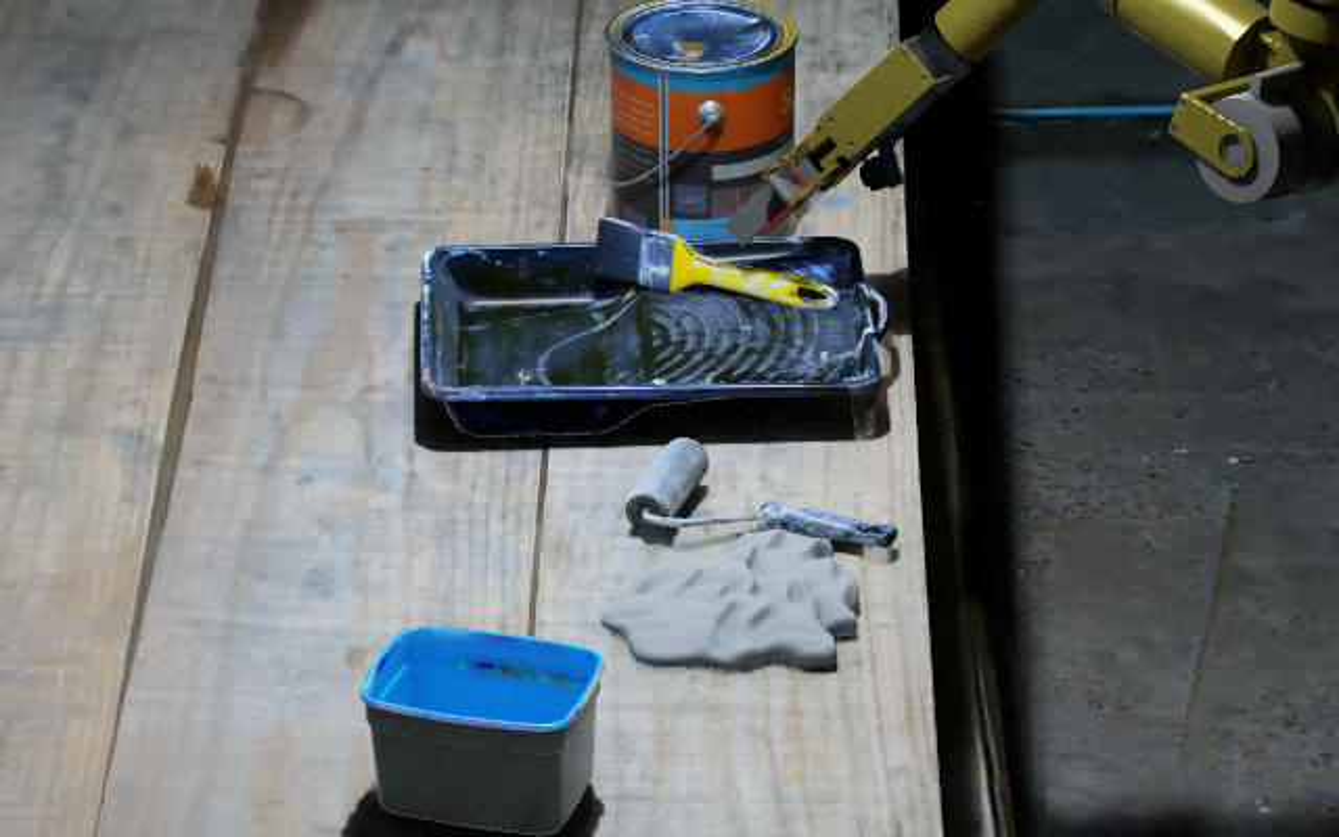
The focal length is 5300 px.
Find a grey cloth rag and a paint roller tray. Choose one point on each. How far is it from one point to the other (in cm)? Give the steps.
Grey cloth rag: at (752, 612), depth ≈ 366.6 cm
Paint roller tray: at (505, 356), depth ≈ 407.1 cm
Difference across the image ≈ 25.8 cm
Depth difference = 407.1 - 366.6 = 40.5 cm
Distance = sqrt(difference across the image^2 + depth difference^2) = sqrt(25.8^2 + 40.5^2) = 48.0 cm
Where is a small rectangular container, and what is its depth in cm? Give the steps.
Pixel: (522, 733)
Opposite edges: (366, 715), (593, 743)
Size in the image = sqrt((593 - 366)^2 + (743 - 715)^2) = 229 px
Physical size ≈ 15.3 cm
Depth = focal length * physical size / size in the image = 5300 * 15.3 / 229 = 354.1 cm
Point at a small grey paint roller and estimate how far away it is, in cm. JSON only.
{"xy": [657, 503], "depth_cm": 380.4}
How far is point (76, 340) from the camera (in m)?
4.108
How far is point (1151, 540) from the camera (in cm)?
520.6
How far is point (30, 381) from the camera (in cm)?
404.5
